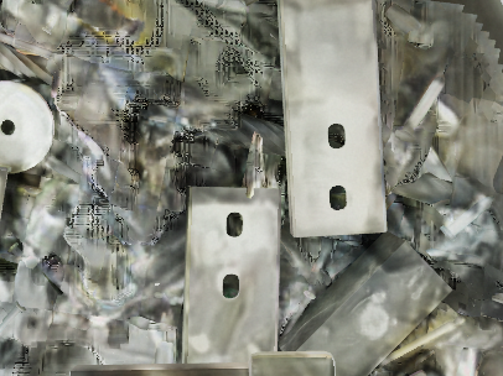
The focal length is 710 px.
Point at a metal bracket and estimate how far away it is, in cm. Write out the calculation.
Location: (233, 332)
Endpoints: (184, 274), (279, 277)
Size in the image = sqrt((279 - 184)^2 + (277 - 274)^2) = 95 px
Real size ≈ 2.1 cm
Distance from the camera = focal length * real size / size in the image = 710 * 2.1 / 95 = 15.7 cm
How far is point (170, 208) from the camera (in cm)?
14.8
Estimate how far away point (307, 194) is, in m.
0.15
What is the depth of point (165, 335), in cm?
15.6
